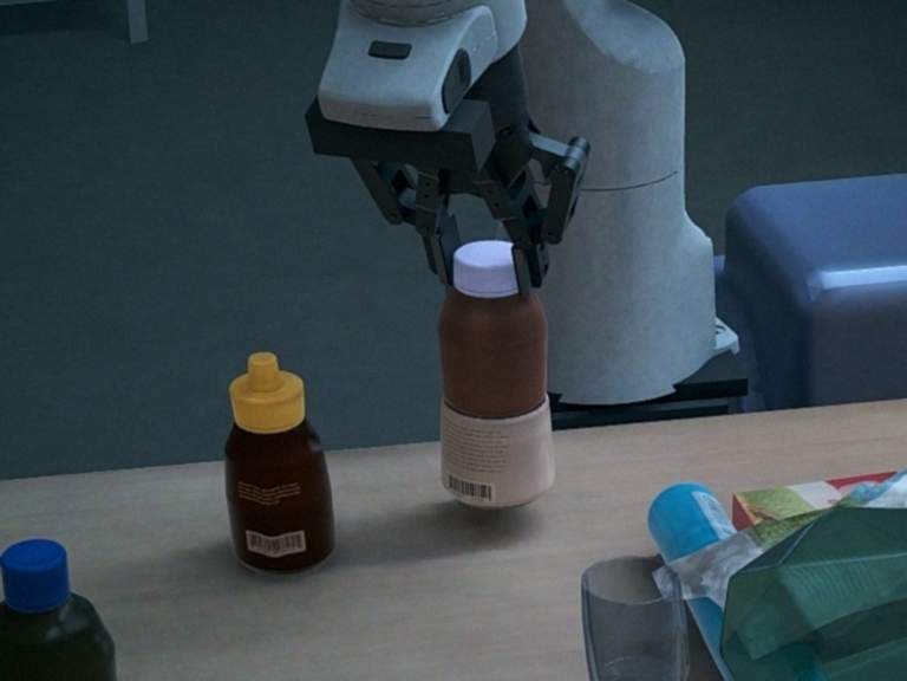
What gripper opening do I need for the brown bottle seen at (498, 348) in meters?
=> 0.06 meters
Is the dark bottle seen at (298, 539)'s width under 0.1 meters?
=> yes
How long is the brown bottle seen at (498, 348) physically in meters?
=> 0.12 meters
Need depth of the brown bottle seen at (498, 348) from the camera. Report lengths in meters.
=> 1.31 meters
Find the distance between the clear cup and the camera. Report lengths in meters.
=> 1.20 meters
For this image, determine the depth of the dark bottle seen at (298, 539). Report lengths in meters.
=> 1.31 meters
